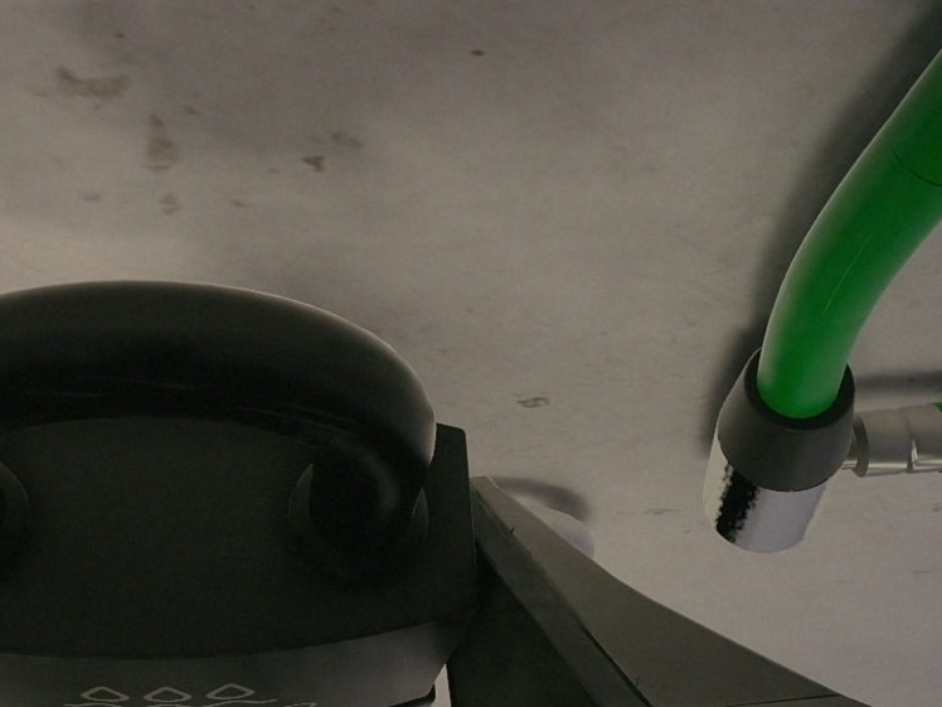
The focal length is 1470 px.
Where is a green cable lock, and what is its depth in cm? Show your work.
Location: (788, 493)
Opposite edges: (714, 438), (842, 465)
Size in pixels = √((842 − 714)² + (465 − 438)²) = 131 px
Physical size ≈ 2.2 cm
Distance from the camera = focal length × physical size ÷ size in pixels = 1470 × 2.2 ÷ 131 = 24.7 cm
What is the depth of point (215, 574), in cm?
12.5
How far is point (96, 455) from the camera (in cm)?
12.9
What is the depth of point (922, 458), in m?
0.260
